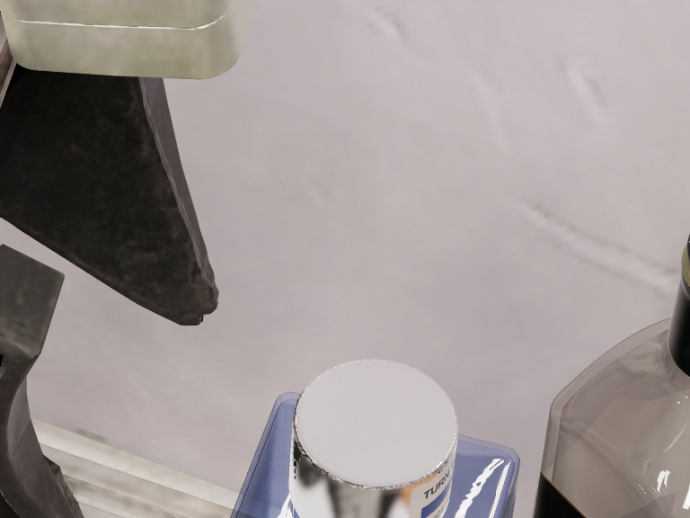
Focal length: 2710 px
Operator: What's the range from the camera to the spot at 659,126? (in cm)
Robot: 80.1 centimeters
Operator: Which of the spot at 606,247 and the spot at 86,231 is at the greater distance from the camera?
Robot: the spot at 606,247
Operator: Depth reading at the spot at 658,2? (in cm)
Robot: 77.0 centimeters
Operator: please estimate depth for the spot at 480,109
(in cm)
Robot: 82.4 centimeters
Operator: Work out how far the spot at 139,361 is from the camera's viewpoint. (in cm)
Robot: 97.3 centimeters
